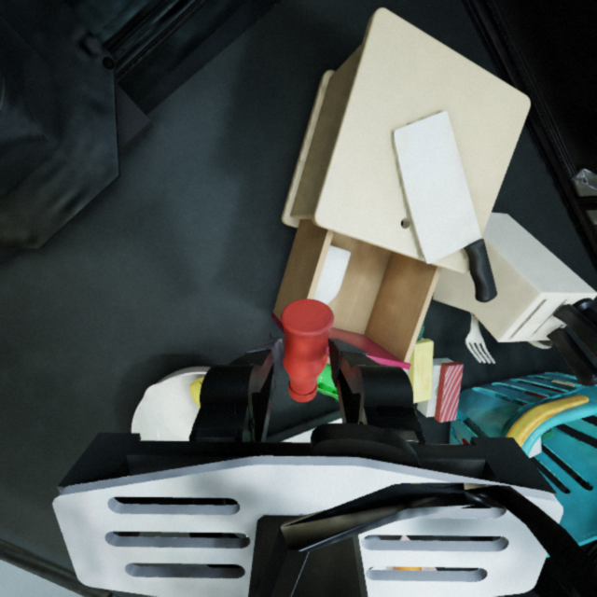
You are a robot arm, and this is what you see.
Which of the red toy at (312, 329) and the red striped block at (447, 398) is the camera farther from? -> red striped block
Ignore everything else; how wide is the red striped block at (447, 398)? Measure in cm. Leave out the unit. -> 2.8
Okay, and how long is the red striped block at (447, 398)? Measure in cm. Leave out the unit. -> 7.7
